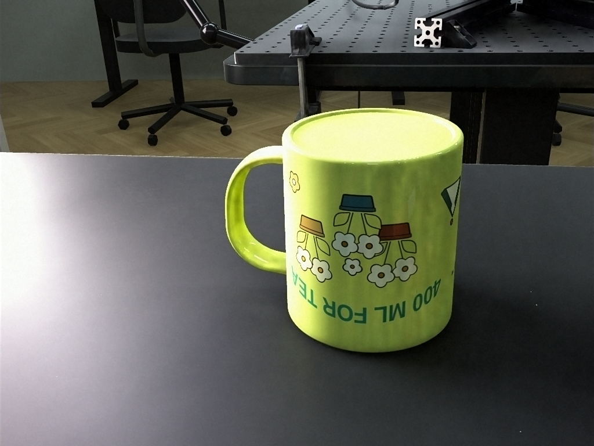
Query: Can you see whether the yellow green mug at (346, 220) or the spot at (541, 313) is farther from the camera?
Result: spot at (541, 313)
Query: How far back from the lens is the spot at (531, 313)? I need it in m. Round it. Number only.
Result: 0.31
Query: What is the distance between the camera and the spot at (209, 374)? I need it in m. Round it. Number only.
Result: 0.28
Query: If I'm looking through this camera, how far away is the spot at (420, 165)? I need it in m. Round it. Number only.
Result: 0.25
